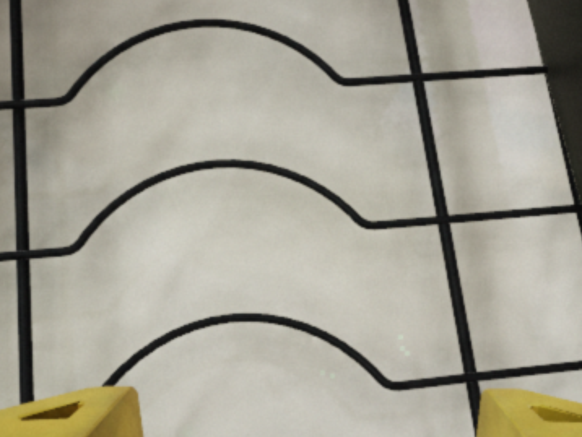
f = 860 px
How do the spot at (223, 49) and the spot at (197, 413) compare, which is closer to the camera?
spot at (197, 413)
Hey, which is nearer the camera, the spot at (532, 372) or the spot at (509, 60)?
spot at (532, 372)
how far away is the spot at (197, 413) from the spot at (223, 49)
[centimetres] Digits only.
9.5
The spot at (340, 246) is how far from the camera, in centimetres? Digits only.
21.3
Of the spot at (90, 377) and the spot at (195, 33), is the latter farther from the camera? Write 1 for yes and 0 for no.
1
